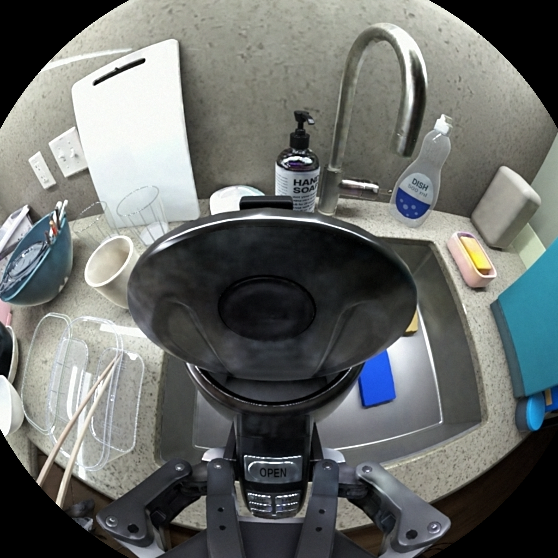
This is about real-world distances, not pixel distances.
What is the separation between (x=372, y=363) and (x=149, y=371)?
404 mm

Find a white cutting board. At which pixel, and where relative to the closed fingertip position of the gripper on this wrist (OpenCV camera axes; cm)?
(129,128), offset (-27.1, -37.9, 14.3)

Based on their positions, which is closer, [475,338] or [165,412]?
[165,412]

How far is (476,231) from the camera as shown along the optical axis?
17.46 inches

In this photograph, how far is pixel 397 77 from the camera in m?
0.223

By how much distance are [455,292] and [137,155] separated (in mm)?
676

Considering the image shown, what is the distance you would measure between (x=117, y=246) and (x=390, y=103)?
21.05 inches

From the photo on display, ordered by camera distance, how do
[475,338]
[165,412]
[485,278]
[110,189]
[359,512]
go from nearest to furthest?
[359,512] < [165,412] < [475,338] < [485,278] < [110,189]

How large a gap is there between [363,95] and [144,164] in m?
0.422

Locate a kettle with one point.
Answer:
(238, 323)

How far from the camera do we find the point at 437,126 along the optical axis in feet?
0.809

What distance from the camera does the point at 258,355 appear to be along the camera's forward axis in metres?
0.064

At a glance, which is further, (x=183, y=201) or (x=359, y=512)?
(x=183, y=201)

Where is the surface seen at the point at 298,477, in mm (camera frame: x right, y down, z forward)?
(10, 102, 79)

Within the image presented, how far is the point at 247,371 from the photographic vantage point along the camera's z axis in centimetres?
8.0

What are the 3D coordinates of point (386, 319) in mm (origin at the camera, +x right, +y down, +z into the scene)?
(32, 12, 59)

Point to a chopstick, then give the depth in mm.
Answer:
(80, 407), 160 mm

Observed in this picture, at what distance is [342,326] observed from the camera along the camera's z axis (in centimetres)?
6.3

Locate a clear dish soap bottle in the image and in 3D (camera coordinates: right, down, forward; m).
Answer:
[406, 208], at (0.274, -0.150, 0.397)

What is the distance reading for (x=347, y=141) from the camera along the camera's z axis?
13.84 inches

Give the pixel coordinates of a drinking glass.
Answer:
(145,207)

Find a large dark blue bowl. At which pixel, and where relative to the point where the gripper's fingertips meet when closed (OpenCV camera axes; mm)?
(59, 253), offset (-432, -153, 150)

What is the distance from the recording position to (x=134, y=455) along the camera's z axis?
180 millimetres
